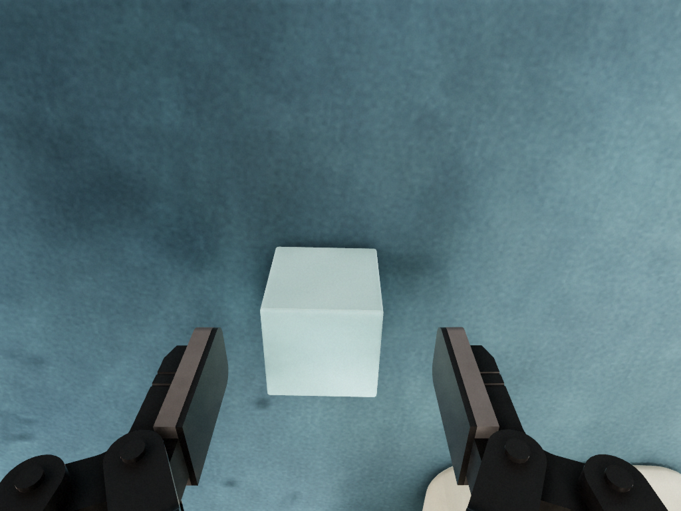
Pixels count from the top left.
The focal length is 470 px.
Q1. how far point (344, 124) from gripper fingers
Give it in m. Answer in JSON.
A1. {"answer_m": 0.069}

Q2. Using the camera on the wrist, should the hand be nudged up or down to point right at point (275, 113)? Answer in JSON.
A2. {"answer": "up"}

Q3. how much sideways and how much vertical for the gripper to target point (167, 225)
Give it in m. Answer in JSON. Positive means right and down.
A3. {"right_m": -0.056, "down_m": -0.023}

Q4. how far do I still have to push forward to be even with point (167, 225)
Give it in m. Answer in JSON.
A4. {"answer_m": 0.037}

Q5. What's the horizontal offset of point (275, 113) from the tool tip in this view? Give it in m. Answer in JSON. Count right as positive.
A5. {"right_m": -0.016}

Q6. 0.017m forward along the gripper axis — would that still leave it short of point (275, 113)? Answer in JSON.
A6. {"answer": true}

